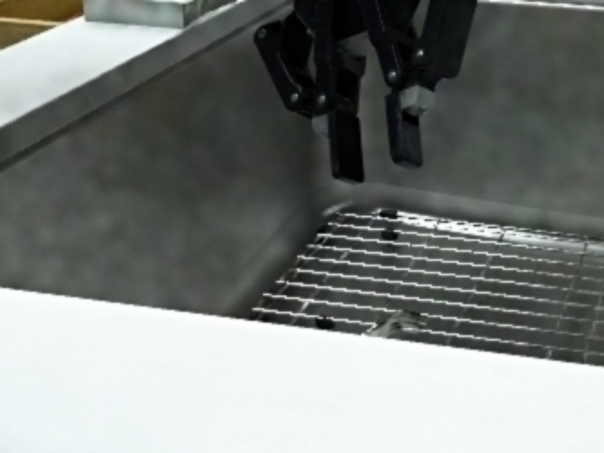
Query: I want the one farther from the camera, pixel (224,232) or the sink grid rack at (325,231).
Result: sink grid rack at (325,231)
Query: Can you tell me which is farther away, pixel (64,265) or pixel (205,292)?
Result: pixel (205,292)
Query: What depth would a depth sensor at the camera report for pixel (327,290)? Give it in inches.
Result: 42.9
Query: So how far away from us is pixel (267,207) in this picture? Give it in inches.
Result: 43.2
